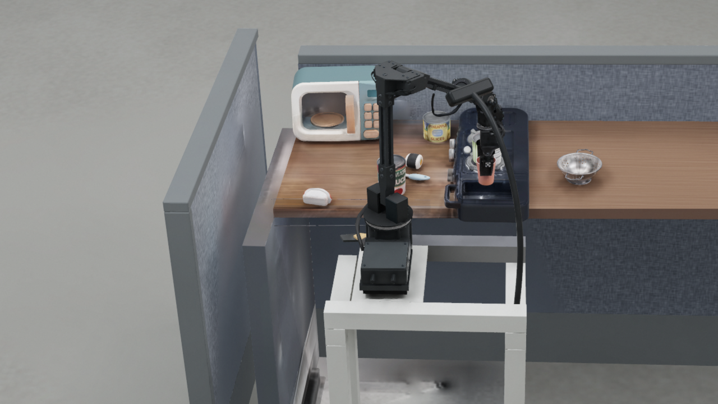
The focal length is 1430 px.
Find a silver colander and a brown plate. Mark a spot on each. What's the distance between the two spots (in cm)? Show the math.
Silver colander: pixel (574, 168), depth ≈ 317.7 cm
Brown plate: pixel (326, 120), depth ≈ 338.2 cm
Offset in the image plane ≈ 56.7 cm
Depth offset = 338.2 - 317.7 = 20.5 cm
Distance = √(offset in the image plane² + depth offset²) = √(56.7² + 20.5²) = 60.3 cm
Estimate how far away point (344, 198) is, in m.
3.131
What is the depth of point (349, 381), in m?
2.885
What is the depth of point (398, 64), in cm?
277.0
